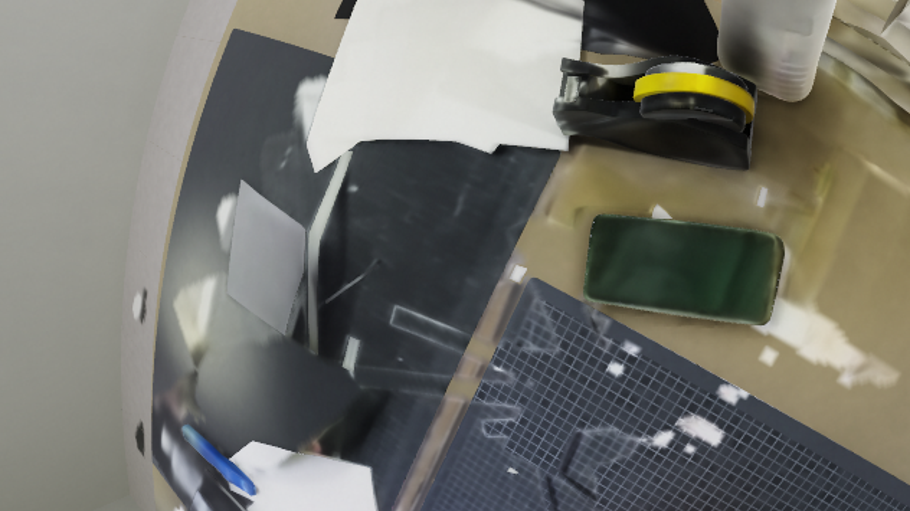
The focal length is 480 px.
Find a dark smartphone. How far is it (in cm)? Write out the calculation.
Location: (671, 271)
Opposite edges: (677, 315), (690, 221)
Size in pixels = √((690 - 677)² + (315 - 221)²) = 95 px
Real size ≈ 7.8 cm
Depth = focal length × real size / size in pixels = 480 × 7.8 / 95 = 39.4 cm
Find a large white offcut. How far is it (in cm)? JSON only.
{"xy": [451, 32], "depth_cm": 42.6}
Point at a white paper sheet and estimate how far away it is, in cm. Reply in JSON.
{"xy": [317, 488], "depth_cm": 58.0}
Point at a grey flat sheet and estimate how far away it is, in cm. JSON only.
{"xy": [269, 285], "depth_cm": 55.8}
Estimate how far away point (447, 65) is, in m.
0.43
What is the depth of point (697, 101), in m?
0.28
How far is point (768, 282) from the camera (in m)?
0.35
